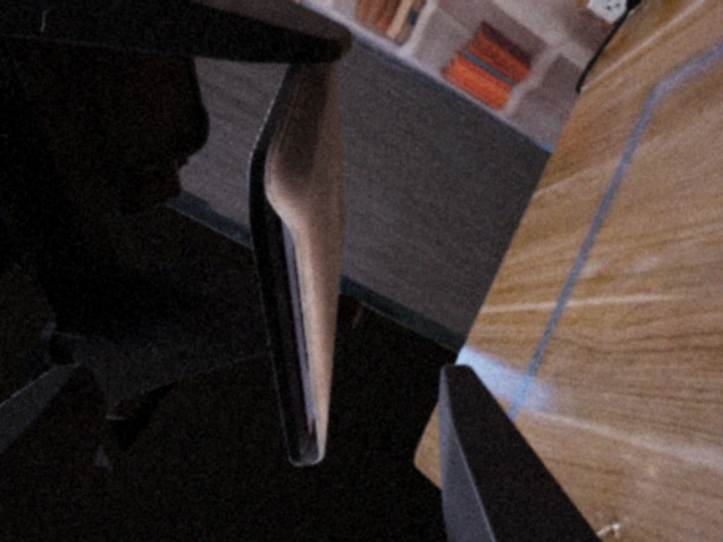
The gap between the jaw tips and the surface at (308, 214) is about 1 inch.
